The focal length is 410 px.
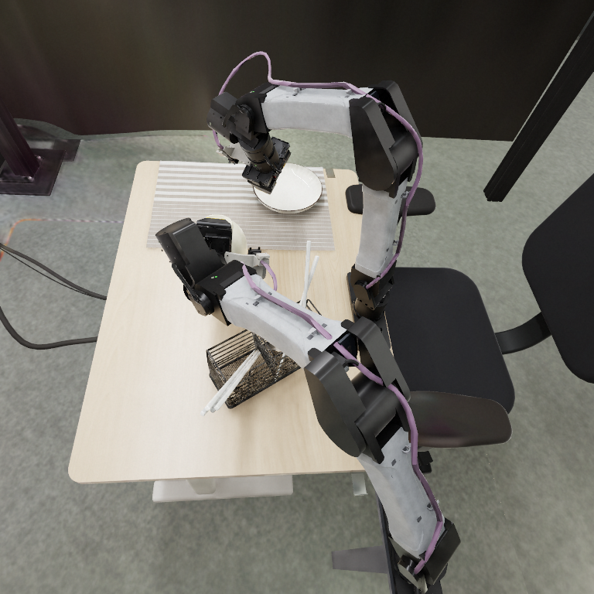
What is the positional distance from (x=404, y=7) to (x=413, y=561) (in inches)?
73.48

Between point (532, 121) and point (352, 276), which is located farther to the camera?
point (532, 121)

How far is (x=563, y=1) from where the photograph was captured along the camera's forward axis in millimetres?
1632

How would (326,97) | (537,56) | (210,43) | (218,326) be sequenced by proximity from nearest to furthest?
(326,97) → (218,326) → (210,43) → (537,56)

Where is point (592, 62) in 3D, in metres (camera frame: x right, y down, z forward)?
(1.083, -0.861, 1.502)

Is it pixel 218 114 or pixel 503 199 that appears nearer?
pixel 218 114

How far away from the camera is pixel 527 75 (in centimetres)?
187.5

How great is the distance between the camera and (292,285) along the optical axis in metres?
0.93

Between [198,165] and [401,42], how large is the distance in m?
1.18

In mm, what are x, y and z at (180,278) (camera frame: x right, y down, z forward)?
(-161, -26, 567)

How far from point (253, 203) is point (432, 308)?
22.84 inches

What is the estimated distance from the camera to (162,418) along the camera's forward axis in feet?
2.42

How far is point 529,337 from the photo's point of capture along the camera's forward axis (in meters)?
1.16

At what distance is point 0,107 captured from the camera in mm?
1585

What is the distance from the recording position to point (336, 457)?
2.402ft

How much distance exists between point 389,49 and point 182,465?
1810 mm

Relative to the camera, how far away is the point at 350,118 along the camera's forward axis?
557 millimetres
